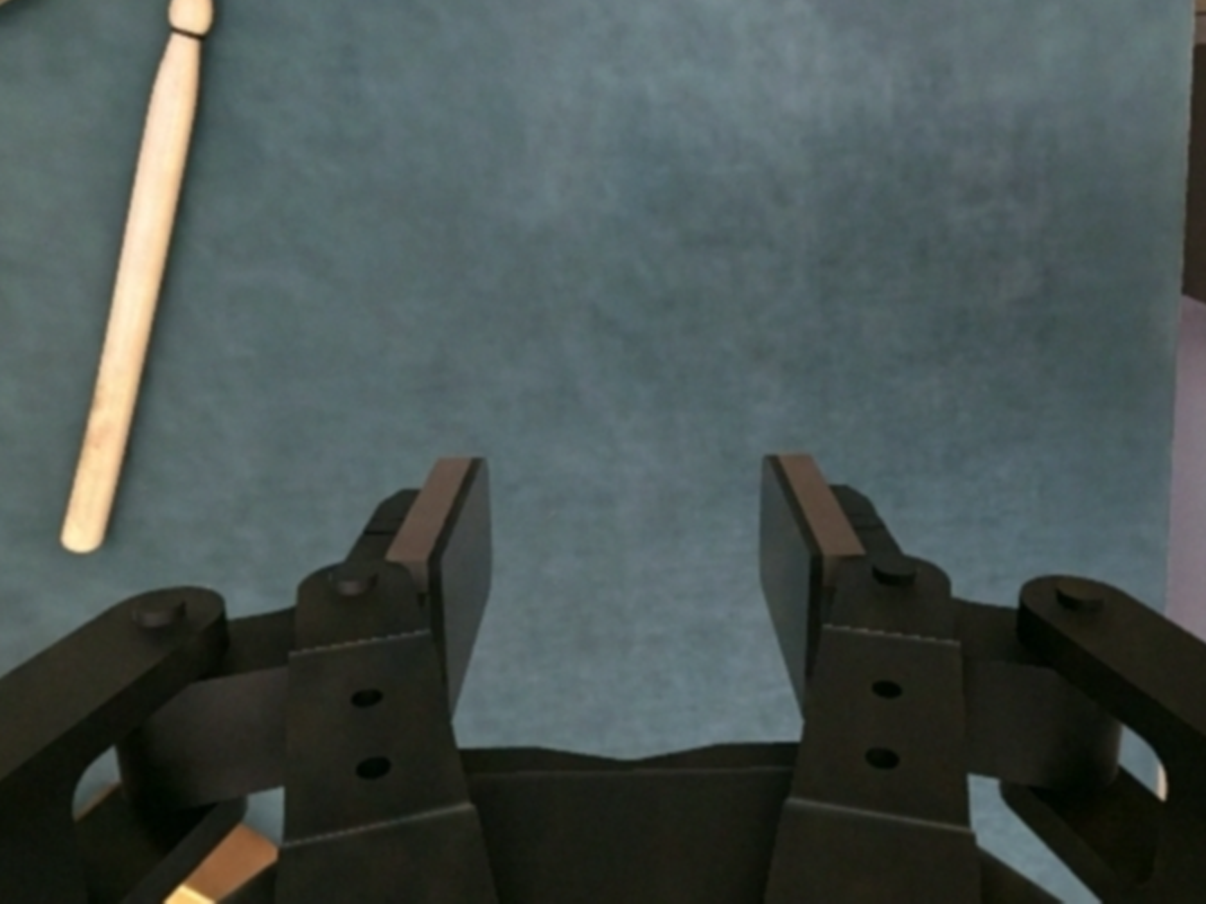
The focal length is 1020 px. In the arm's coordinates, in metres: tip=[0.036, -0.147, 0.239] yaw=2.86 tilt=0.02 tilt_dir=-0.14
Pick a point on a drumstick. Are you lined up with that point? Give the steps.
Drumstick: pixel (161, 188)
Going straight down, the gripper lands at: (639, 242)
Error right in the image ≈ -0.182 m
Error up in the image ≈ 0.022 m
Image right, in the arm's axes = (cos(yaw), sin(yaw)) = (cos(2.86), sin(2.86)) = (-0.961, 0.278)
Image up, in the arm's axes = (-sin(yaw), cos(yaw)) = (-0.278, -0.961)
Move = error right × image right + error up × image up = -0.182 × (-0.961, 0.278) + 0.022 × (-0.278, -0.961) = (0.169, -0.072) m
Goal = tip + move = (0.036, -0.147) + (0.169, -0.072) = (0.205, -0.219) m
Distance to move = √(0.169² + (-0.072)²) = 0.184 m
Lined up (within 0.02 m)? 0.184 ≥ 0.02, so no
